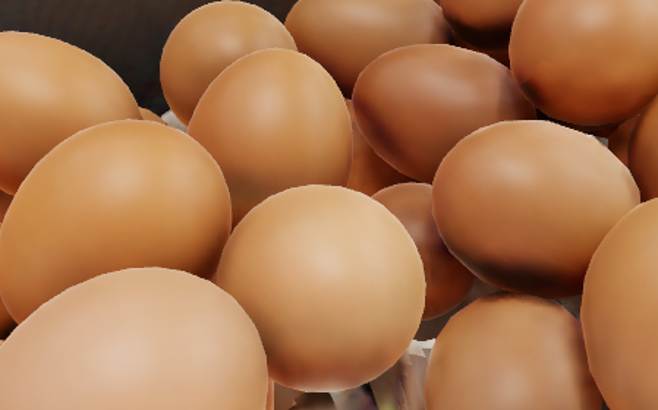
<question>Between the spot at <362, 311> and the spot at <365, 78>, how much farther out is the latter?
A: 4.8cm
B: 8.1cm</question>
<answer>B</answer>
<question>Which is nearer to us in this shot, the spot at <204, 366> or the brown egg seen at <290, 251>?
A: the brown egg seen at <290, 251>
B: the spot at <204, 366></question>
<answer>B</answer>
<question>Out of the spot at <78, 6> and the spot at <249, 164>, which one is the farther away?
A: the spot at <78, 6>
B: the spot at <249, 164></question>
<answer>A</answer>
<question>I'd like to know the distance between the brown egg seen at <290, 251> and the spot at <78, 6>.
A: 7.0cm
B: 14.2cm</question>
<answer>B</answer>
